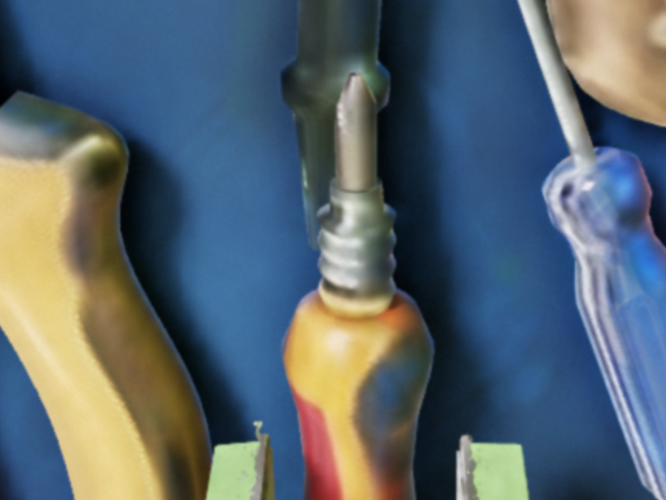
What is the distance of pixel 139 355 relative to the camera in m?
0.16

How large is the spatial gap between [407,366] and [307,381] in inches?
0.56

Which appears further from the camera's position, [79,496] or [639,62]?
[79,496]

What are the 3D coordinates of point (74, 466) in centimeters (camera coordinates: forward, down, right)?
(17.0, 3.4, -4.1)

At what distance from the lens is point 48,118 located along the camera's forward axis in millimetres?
148

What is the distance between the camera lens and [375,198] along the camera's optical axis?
0.478 ft

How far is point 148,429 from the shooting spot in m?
0.17

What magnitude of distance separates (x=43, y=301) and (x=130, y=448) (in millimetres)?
27

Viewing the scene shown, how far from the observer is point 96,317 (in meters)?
0.16

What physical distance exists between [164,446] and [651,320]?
0.08 meters

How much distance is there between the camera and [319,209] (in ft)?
0.51

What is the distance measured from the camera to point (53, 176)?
0.484 feet

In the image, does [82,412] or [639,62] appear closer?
[639,62]

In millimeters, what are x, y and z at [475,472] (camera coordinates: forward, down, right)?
(146, 30, 19)

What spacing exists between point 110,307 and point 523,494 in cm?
6.4

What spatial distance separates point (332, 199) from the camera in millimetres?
147
